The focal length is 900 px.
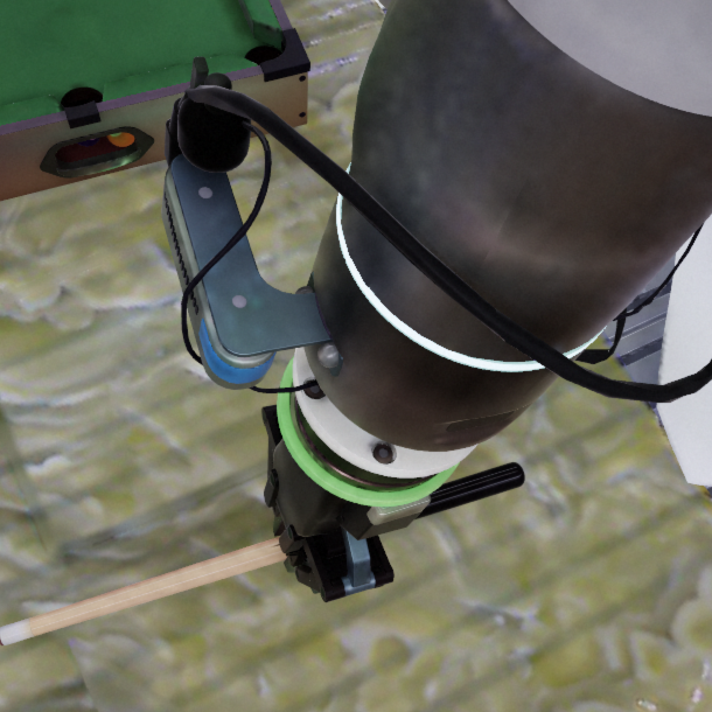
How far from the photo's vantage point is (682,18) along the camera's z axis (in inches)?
7.18

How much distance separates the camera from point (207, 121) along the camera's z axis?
0.304m

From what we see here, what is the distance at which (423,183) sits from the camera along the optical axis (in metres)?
0.233

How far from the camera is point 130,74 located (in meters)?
0.737

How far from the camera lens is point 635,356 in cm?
72.1

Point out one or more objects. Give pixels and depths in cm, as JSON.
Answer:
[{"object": "mini pool table", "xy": [96, 30], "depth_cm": 75.6}, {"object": "wooden cue stick", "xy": [230, 560], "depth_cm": 56.8}]

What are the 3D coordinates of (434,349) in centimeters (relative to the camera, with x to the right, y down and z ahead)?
(2.4, -0.2, 27.5)

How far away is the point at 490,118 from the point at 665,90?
0.038 meters

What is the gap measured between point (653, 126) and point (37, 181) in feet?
2.085

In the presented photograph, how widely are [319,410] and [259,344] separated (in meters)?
0.068

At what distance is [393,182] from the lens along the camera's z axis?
9.64 inches

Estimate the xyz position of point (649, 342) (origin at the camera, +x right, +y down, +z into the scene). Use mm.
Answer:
(233, -10, 715)

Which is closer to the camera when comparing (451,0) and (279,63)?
(451,0)

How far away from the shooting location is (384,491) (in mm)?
393

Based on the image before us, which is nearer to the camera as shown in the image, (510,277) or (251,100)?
(510,277)

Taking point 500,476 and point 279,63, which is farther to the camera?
point 279,63

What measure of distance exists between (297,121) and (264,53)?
0.061m

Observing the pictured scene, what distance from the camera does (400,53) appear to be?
22.9cm
